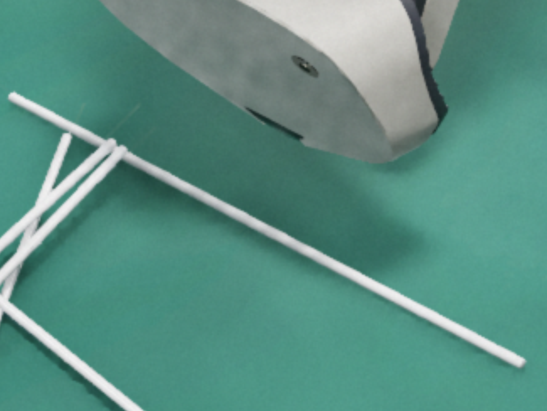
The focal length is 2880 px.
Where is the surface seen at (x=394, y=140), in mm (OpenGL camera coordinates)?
(17, 9, -399)

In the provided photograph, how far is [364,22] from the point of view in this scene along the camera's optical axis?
15.23 inches

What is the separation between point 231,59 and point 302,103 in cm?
1.3

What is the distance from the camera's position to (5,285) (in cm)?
43.1

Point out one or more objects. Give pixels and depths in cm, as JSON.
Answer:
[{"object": "thin white rod", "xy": [463, 334], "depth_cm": 41.9}]

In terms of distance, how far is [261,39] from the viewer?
39.4 cm

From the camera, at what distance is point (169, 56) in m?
0.43

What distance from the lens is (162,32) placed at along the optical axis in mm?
424

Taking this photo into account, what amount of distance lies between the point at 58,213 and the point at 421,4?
6.4 centimetres

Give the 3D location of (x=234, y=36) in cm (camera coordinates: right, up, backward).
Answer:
(-0.5, 2.4, -40.1)

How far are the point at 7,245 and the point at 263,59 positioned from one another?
0.06m

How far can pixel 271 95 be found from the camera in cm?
41.5

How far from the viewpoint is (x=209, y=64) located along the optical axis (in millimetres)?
423

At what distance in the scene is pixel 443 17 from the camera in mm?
429
